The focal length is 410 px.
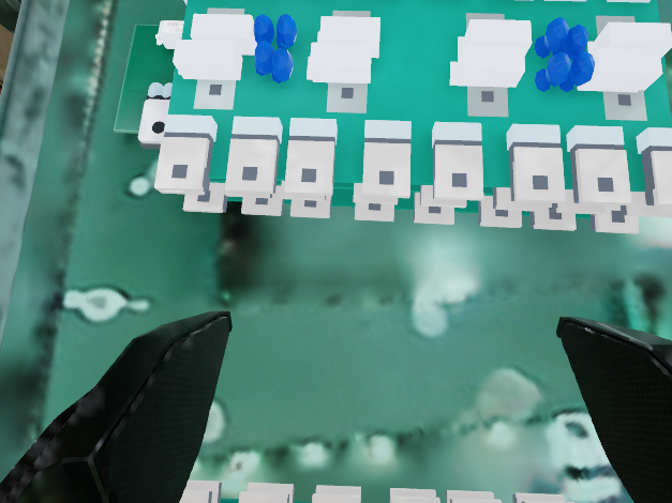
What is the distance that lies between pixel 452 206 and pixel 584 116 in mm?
54

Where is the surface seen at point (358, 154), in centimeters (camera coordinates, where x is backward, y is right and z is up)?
(-13.4, 0.8, 3.2)

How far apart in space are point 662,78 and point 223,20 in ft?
0.485

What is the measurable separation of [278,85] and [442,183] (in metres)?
0.066

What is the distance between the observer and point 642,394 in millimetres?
70

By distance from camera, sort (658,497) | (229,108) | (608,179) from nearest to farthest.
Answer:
(658,497), (608,179), (229,108)

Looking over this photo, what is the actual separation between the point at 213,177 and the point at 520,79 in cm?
10.7

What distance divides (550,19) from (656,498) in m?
0.145

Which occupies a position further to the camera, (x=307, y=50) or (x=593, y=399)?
(x=307, y=50)

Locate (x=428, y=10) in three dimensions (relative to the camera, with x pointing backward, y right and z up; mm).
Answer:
(-145, 33, 86)

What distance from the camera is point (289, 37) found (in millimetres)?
138

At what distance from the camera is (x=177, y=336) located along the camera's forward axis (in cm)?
7.8

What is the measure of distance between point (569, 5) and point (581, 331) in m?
0.120

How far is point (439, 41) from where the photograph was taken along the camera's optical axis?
142 millimetres

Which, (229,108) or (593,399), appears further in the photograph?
(229,108)

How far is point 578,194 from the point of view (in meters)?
0.122

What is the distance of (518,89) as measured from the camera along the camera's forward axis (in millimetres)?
136

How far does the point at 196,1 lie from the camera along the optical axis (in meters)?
0.152

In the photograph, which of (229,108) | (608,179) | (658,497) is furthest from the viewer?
(229,108)

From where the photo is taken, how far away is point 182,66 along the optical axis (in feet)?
0.453

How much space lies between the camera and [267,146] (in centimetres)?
13.0

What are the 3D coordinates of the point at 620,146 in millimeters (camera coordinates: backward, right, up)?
(-123, 88, 33)

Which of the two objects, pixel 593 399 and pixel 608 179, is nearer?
pixel 593 399
